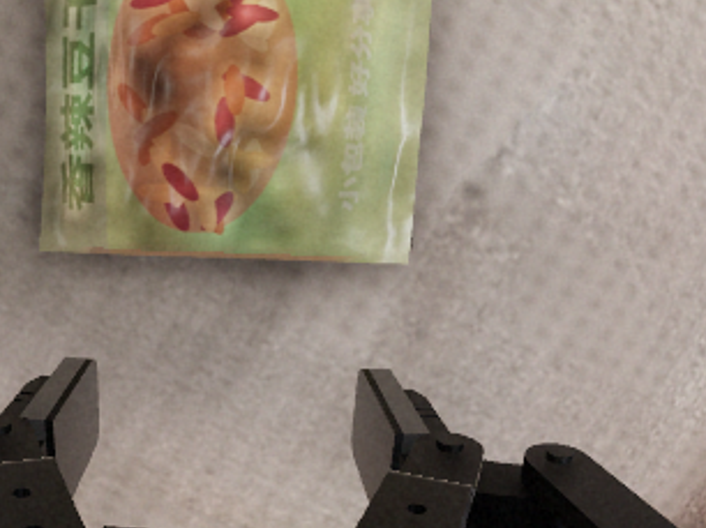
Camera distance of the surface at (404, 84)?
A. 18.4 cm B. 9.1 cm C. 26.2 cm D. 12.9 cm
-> A.
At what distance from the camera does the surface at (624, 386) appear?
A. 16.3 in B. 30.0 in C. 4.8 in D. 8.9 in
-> D.
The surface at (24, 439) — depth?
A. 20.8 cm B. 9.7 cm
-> B.
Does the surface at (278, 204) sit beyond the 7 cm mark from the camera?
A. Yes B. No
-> A.
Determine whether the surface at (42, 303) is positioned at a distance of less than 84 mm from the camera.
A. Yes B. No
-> B.
